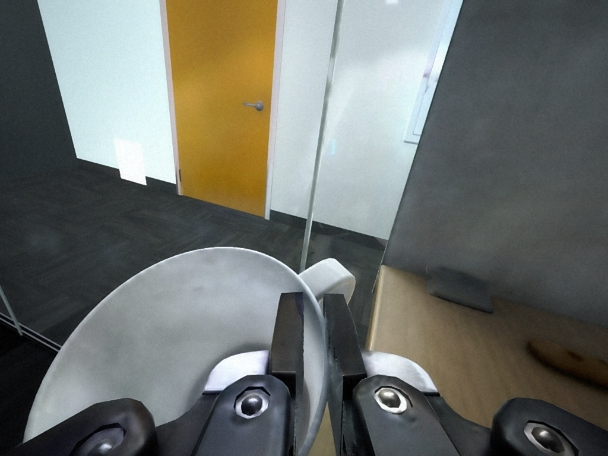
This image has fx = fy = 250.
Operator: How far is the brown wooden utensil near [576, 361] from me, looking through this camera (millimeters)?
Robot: 191
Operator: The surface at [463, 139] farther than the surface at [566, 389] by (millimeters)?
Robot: 62
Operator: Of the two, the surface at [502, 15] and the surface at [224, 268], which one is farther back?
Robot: surface at [502, 15]
